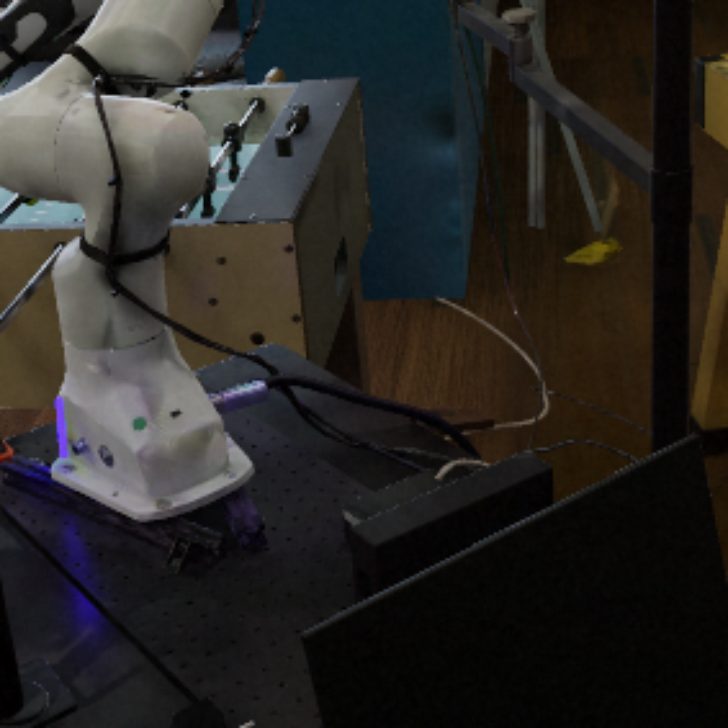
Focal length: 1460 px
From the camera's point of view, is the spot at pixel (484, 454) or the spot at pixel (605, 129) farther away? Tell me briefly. Probably the spot at pixel (484, 454).
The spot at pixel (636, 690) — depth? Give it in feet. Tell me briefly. That's 3.5 feet.
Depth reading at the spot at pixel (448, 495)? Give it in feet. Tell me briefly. It's about 4.3 feet away.
